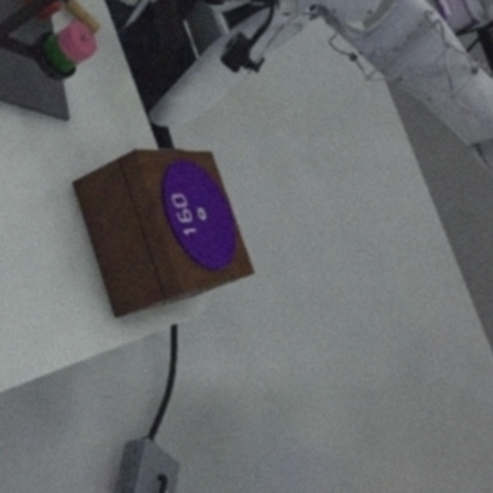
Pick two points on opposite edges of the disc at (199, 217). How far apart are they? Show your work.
Physical span ≈ 14.0 cm
Edges: (172, 162), (224, 267)
Span in pixels = √((224 - 172)² + (267 - 162)²) = 117 px
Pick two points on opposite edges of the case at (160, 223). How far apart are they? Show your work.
Physical span ≈ 17.9 cm
Edges: (136, 149), (185, 297)
Span in pixels = √((185 - 136)² + (297 - 149)²) = 156 px
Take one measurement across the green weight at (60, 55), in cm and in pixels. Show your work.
Physical span ≈ 4.0 cm
Edges: (50, 38), (69, 70)
Span in pixels = √((69 - 50)² + (70 - 38)²) = 37 px
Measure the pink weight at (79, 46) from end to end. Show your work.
Physical span ≈ 4.0 cm
Edges: (65, 27), (88, 57)
Span in pixels = √((88 - 65)² + (57 - 27)²) = 38 px
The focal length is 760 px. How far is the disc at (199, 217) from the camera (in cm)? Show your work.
Depth = focal length · physical span / span in pixels = 760 · 14.0 / 117 = 90.9 cm
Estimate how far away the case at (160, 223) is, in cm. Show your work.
Depth = focal length · physical span / span in pixels = 760 · 17.9 / 156 = 87.2 cm
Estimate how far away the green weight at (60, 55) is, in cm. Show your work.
Depth = focal length · physical span / span in pixels = 760 · 4.0 / 37 = 82.2 cm
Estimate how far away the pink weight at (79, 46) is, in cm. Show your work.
Depth = focal length · physical span / span in pixels = 760 · 4.0 / 38 = 80.0 cm
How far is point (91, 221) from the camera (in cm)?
90.1
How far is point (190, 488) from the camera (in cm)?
196.4
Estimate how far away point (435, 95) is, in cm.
100.4
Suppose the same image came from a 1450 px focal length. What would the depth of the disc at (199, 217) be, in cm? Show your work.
Depth = focal length · physical span / span in pixels = 1450 · 14.0 / 117 = 173.5 cm
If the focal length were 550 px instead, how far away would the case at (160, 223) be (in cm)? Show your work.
Depth = focal length · physical span / span in pixels = 550 · 17.9 / 156 = 63.1 cm
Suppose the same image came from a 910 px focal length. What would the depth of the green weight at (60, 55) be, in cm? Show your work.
Depth = focal length · physical span / span in pixels = 910 · 4.0 / 37 = 98.4 cm
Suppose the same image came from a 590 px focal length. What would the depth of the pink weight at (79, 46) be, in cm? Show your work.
Depth = focal length · physical span / span in pixels = 590 · 4.0 / 38 = 62.1 cm
